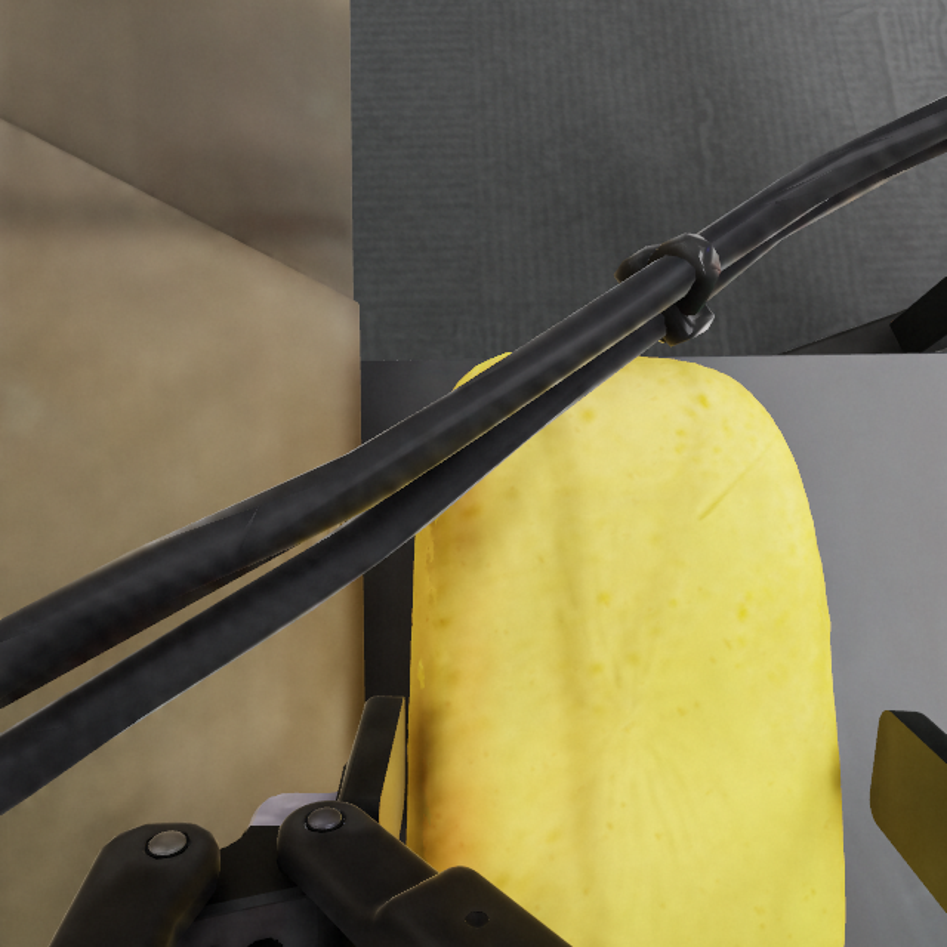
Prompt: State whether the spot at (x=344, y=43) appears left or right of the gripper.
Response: left

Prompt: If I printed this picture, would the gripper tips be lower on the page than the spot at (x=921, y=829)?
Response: no

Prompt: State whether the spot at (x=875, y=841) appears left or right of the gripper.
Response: right

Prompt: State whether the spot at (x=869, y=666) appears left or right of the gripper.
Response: right

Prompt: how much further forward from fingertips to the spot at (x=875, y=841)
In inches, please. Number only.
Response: 1.7

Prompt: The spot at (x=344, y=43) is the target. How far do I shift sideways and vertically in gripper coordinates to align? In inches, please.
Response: left 2.7 and up 6.1

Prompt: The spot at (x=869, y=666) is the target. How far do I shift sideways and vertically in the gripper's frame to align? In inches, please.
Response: right 3.0 and down 0.5

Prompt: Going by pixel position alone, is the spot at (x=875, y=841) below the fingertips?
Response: yes

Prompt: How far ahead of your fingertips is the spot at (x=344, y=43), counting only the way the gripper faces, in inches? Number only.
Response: 3.4

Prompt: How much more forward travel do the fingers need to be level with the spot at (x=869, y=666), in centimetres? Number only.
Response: 6.1

